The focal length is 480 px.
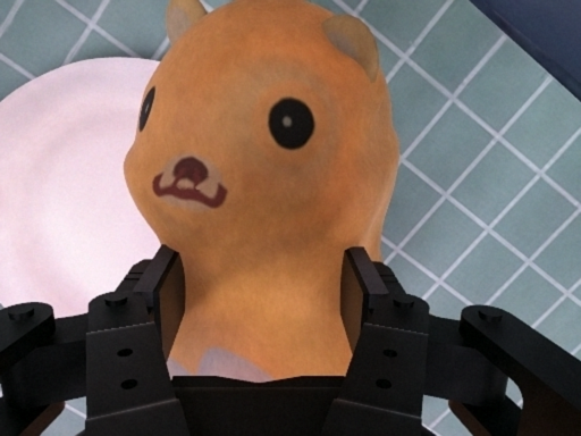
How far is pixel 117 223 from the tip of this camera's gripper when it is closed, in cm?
18.8

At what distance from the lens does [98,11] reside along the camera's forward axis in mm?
273

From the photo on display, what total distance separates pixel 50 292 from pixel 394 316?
275 millimetres

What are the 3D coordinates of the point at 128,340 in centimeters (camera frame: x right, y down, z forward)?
(-2.8, 2.1, 8.4)

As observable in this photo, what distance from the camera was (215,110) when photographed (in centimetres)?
12.4

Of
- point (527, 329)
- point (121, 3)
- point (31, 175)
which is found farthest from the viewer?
point (31, 175)

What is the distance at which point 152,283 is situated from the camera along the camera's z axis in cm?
12.1

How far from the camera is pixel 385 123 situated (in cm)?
15.5

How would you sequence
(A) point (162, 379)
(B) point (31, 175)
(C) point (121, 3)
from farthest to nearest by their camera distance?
(B) point (31, 175) → (C) point (121, 3) → (A) point (162, 379)

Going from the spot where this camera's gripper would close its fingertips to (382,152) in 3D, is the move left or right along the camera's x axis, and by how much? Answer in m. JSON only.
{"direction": "right", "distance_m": 0.038}

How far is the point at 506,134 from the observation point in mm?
298

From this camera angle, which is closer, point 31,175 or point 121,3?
point 121,3

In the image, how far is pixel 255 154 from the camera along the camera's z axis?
0.407ft

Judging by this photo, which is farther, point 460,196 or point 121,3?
point 460,196

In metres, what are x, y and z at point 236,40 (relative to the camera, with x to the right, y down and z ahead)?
(-0.014, -0.047, 0.128)

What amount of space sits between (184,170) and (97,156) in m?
0.19

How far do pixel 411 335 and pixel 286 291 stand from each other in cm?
6.0

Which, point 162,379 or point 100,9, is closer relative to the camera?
point 162,379

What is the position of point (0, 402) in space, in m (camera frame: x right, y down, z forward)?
(-0.063, 0.040, 0.104)

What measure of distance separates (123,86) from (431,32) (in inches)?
7.06

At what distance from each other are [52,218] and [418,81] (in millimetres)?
244

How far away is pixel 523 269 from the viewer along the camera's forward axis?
326mm

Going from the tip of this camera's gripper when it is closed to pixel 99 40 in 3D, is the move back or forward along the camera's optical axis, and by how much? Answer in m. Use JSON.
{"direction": "forward", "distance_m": 0.125}

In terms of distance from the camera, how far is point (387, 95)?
158 mm

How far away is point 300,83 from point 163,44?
0.608 feet

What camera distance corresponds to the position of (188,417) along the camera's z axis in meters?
0.07

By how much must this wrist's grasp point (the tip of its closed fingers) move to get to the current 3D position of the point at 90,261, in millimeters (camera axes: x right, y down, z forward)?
(-123, 10, 164)
